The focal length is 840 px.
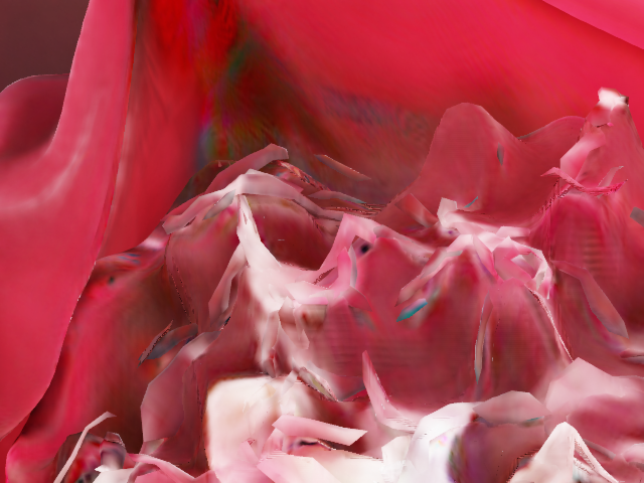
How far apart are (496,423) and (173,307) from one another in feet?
0.33

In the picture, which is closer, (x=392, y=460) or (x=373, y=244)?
(x=392, y=460)

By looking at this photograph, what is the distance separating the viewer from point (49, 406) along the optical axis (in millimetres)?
205

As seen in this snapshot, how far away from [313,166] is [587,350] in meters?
0.12

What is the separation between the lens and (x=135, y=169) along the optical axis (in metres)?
0.26

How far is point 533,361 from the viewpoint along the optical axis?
0.18 meters

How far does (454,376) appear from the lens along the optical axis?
205 millimetres

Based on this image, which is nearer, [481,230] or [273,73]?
[481,230]

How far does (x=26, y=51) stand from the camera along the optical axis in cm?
40.4

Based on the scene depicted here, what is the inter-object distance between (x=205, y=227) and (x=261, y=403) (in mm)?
53

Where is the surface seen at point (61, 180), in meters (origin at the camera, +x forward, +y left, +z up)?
(0.232, 0.072, 0.017)

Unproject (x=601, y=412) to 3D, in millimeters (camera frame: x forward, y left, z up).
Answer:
(176, -59, -36)

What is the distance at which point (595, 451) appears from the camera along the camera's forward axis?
17.3 centimetres

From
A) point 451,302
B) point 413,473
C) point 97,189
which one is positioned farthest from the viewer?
point 97,189

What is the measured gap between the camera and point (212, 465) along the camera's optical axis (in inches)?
6.82

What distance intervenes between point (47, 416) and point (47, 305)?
0.03 m

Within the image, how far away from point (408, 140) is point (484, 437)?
100 mm

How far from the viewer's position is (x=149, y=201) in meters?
0.28

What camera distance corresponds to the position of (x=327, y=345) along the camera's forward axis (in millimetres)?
200

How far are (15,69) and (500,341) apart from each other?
318 mm

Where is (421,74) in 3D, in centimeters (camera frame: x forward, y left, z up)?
(22.0, -2.6, 4.4)

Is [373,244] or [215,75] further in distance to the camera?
[215,75]

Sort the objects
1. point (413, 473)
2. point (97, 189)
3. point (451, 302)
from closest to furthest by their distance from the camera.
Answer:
point (413, 473) → point (451, 302) → point (97, 189)
